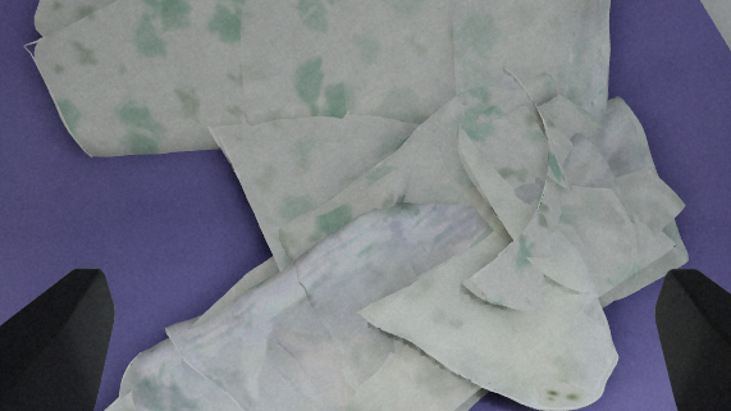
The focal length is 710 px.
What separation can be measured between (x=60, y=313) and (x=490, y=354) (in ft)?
0.497

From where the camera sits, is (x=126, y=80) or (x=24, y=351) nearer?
(x=24, y=351)

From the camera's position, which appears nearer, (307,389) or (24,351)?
(24,351)

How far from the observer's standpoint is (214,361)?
0.726 feet

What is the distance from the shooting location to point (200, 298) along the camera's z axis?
23.7 centimetres

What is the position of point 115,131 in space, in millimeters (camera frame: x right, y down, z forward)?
(-81, -24, 234)

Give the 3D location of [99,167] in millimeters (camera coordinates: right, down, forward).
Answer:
(-89, -13, 239)

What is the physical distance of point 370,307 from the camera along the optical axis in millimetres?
224

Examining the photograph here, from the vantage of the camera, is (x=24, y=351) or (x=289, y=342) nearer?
(x=24, y=351)

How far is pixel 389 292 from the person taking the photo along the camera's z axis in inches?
8.82

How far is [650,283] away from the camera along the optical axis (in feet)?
0.771

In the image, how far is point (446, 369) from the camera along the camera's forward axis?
8.85 inches

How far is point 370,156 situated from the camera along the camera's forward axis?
231mm

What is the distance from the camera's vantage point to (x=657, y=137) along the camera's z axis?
9.31 inches

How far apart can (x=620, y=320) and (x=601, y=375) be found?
0.068 feet

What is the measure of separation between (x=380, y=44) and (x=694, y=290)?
0.148 metres

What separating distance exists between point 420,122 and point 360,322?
6.7 centimetres

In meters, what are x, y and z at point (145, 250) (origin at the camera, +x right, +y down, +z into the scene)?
(-0.073, 0.015, 0.237)

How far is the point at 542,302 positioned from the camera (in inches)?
8.83

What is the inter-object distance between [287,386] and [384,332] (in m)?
0.035
